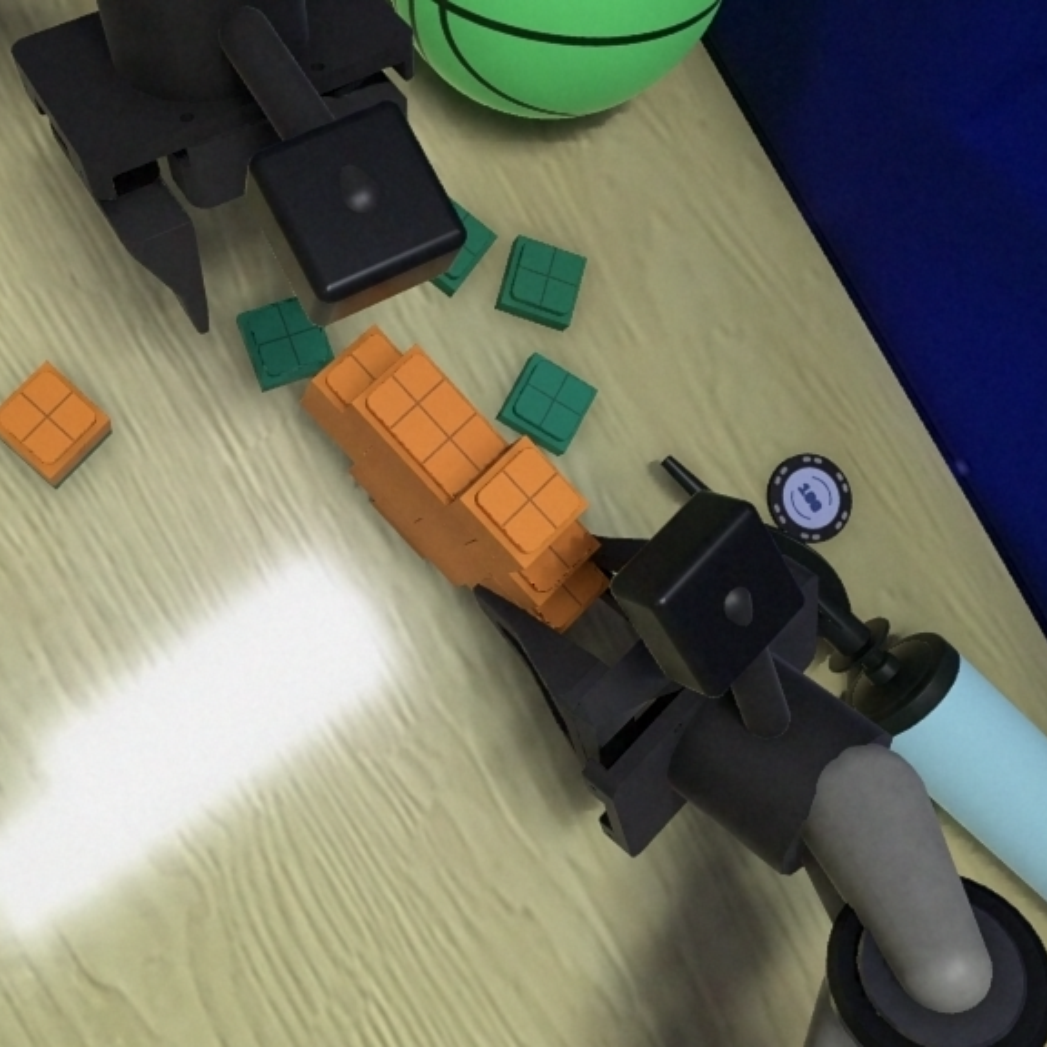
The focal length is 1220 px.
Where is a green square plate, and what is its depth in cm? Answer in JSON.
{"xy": [555, 413], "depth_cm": 50.5}
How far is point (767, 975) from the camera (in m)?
0.51
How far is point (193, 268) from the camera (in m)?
0.37
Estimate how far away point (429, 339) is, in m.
0.51
